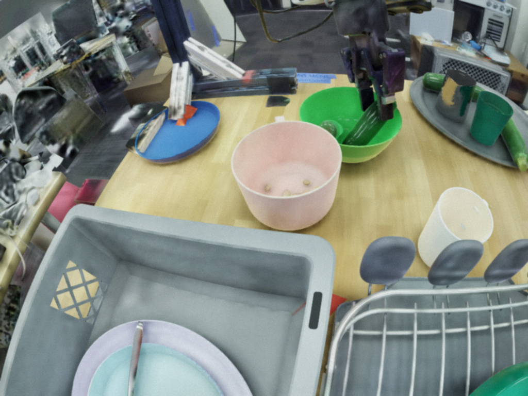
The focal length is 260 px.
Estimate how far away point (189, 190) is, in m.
0.405
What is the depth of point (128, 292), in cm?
30.5
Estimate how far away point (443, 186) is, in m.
0.333
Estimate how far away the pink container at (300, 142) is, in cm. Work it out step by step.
Real size ≈ 14.1 cm
Edge pixels: (269, 226), (298, 121)
Size in the image = √((298 - 269)² + (226 - 121)²) = 109 px
Depth = focal length · real size / size in the image = 260 · 14.1 / 109 = 33.6 cm
